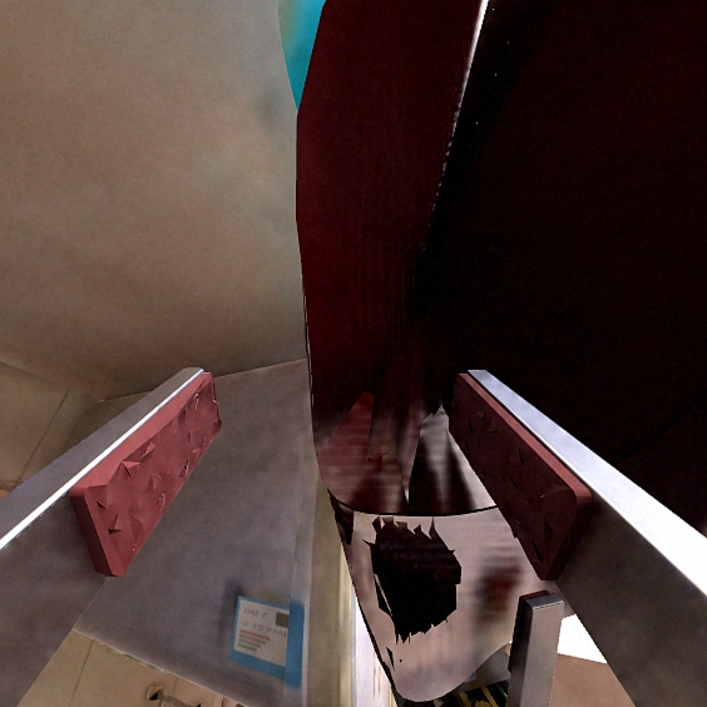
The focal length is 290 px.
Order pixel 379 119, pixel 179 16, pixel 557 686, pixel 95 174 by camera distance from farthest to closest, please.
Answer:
pixel 557 686 → pixel 95 174 → pixel 179 16 → pixel 379 119

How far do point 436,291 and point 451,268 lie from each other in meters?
0.014

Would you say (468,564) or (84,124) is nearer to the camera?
(468,564)

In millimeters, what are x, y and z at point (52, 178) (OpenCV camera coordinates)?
(-320, -183, 301)

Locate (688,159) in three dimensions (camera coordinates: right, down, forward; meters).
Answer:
(0.093, -0.053, 0.091)

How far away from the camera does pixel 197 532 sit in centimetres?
40.5

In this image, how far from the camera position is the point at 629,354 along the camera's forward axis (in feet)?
0.382

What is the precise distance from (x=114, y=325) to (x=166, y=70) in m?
0.429

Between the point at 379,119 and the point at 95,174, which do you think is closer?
the point at 379,119

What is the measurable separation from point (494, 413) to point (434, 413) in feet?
0.287

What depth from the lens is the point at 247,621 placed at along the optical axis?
0.321 m

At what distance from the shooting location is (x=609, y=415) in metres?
0.125

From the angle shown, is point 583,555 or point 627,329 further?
point 627,329

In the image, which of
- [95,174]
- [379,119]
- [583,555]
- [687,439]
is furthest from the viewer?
[95,174]

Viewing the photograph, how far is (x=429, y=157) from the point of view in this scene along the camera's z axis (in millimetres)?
90

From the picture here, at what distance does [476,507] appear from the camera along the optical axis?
0.132 m

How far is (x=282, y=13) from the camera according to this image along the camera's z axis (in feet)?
0.504

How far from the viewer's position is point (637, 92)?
0.283ft

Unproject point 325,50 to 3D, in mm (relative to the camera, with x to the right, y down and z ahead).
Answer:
(-4, -44, 45)

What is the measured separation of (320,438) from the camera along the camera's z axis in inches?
2.92

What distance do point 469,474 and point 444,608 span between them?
0.057m

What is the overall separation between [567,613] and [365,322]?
0.186 m

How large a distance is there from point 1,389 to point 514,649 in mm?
1016
